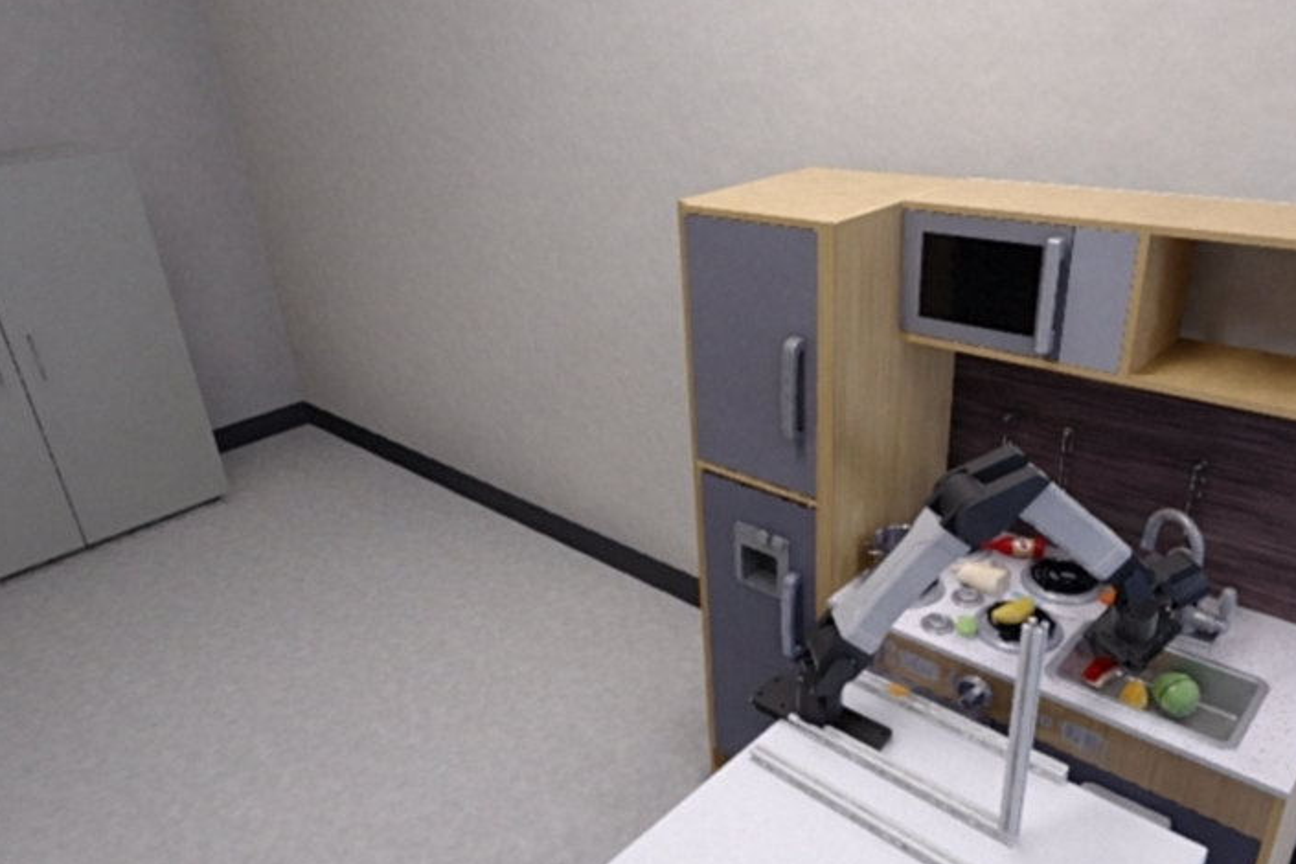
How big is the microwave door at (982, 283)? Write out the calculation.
True size ~ 25.7 cm
Edge pixels: (903, 273), (1067, 294)
Size in pixels = sqrt((1067 - 903)**2 + (294 - 273)**2) = 165 px
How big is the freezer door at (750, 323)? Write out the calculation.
True size ~ 42.3 cm
Edge pixels: (750, 221), (750, 475)
Size in pixels = 475 - 221 = 254 px
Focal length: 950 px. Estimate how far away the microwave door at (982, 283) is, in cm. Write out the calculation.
Distance = focal length * true size / size in pixels = 950 * 25.7 / 165 = 148.0 cm
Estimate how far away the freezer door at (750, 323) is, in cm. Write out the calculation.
Distance = focal length * true size / size in pixels = 950 * 42.3 / 254 = 158.2 cm
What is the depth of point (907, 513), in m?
1.72
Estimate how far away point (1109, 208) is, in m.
1.30
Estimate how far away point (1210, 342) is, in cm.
140.1
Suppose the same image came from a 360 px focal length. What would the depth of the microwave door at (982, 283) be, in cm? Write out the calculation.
Distance = focal length * true size / size in pixels = 360 * 25.7 / 165 = 56.1 cm
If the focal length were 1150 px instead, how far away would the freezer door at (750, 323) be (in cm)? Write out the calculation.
Distance = focal length * true size / size in pixels = 1150 * 42.3 / 254 = 191.5 cm
